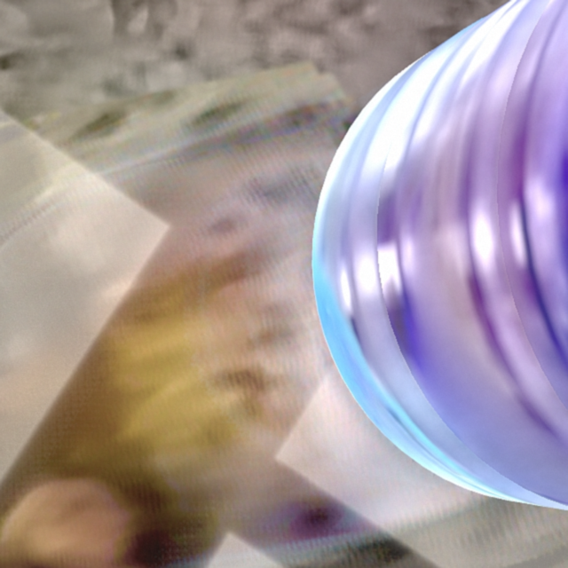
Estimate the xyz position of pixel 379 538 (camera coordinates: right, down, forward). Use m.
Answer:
(0.052, 0.138, 0.781)

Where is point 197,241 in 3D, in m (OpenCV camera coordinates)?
(-0.046, -0.023, 0.768)

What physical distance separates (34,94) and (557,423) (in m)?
0.350

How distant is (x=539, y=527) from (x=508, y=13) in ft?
1.091

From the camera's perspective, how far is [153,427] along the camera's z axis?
75.5 cm

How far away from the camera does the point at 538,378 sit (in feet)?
1.757

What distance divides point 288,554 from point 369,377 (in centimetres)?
12.2

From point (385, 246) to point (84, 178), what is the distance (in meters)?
0.194

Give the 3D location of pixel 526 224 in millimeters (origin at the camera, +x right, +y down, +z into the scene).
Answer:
(83, -20, 492)

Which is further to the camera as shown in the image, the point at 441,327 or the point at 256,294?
the point at 256,294

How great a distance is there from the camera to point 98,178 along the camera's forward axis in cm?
75.7

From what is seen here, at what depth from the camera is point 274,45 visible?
2.585 feet

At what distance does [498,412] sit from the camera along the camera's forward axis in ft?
1.909

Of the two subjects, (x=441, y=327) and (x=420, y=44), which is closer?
(x=441, y=327)

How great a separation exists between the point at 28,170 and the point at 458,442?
0.264m

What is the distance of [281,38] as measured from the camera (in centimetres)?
78.9

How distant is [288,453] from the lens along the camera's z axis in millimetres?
772

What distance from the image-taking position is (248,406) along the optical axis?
76.8 cm

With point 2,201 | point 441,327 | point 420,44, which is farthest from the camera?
point 420,44

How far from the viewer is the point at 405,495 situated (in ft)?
2.581

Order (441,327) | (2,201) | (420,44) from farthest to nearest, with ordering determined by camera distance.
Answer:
(420,44) > (2,201) > (441,327)

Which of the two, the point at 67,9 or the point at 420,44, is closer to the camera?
the point at 67,9

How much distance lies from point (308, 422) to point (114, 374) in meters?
0.109
